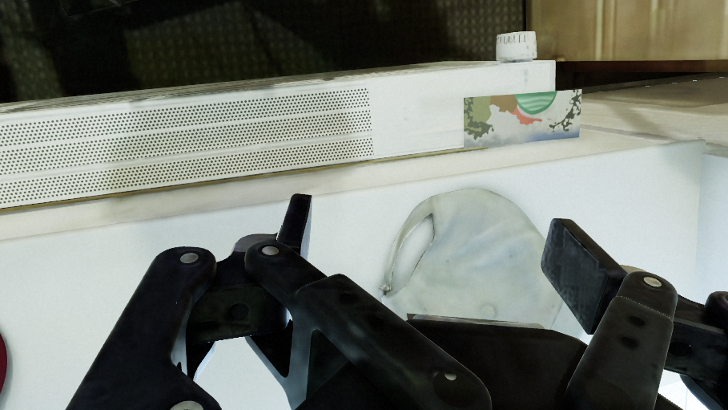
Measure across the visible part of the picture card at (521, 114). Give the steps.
Real span ~ 7.6 cm
Edge pixels: (520, 94), (524, 142)
Apparent span = sqrt((524 - 520)**2 + (142 - 94)**2) = 48 px
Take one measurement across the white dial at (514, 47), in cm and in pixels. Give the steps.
Real span ~ 5.9 cm
Edge pixels: (496, 47), (536, 47)
Apparent span = 536 - 496 = 40 px
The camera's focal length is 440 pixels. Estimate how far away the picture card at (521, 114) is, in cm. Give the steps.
Distance = focal length * real span / apparent span = 440 * 7.6 / 48 = 69.7 cm
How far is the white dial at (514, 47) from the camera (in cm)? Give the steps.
Distance = focal length * real span / apparent span = 440 * 5.9 / 40 = 64.9 cm
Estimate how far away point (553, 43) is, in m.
1.191
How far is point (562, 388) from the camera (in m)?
0.080
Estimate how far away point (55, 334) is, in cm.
43.3
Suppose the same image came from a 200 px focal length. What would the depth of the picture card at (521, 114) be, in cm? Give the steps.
Distance = focal length * real span / apparent span = 200 * 7.6 / 48 = 31.7 cm
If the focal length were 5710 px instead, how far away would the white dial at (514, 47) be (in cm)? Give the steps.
Distance = focal length * real span / apparent span = 5710 * 5.9 / 40 = 842.2 cm
